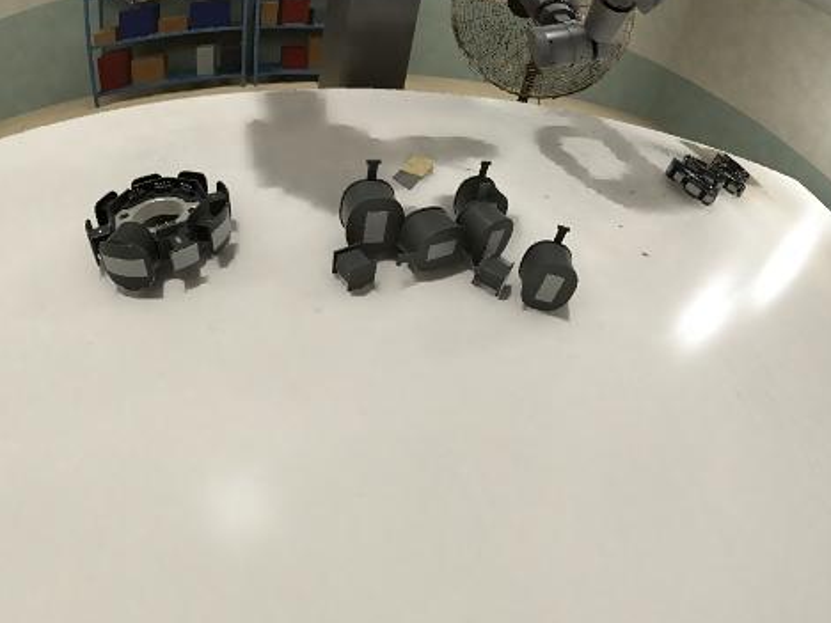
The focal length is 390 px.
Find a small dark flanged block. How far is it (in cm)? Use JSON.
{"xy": [359, 270], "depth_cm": 18.7}
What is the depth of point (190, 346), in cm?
15.4
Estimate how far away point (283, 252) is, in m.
0.207
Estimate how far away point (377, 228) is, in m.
0.204
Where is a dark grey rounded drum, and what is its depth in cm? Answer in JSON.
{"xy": [377, 228], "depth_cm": 20.4}
